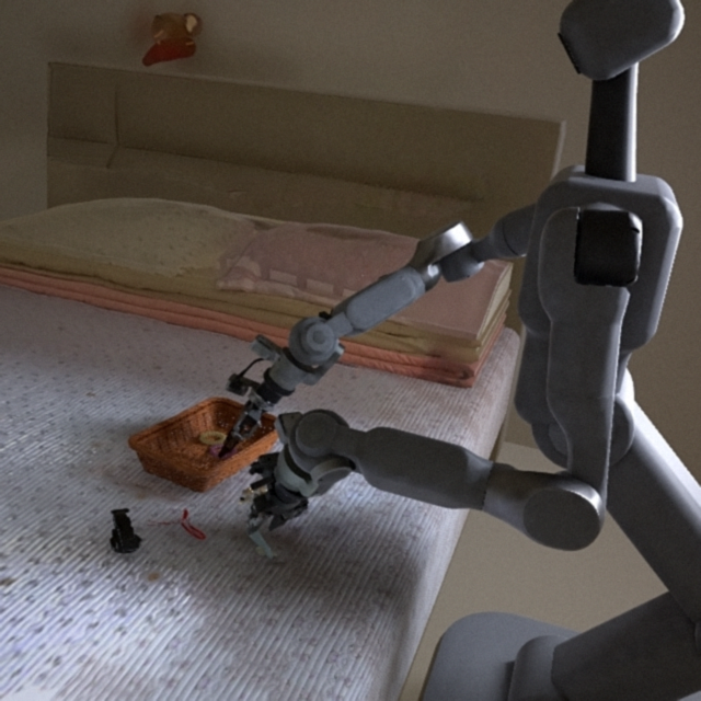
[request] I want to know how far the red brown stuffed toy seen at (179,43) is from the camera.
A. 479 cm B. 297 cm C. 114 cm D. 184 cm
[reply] B.
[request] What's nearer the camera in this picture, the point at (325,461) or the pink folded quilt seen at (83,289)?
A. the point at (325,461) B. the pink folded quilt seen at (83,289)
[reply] A.
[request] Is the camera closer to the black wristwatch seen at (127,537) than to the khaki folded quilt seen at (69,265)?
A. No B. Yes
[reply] B.
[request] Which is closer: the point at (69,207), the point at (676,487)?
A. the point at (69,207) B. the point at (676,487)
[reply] B.
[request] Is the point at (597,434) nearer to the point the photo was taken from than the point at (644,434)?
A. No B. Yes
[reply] B.
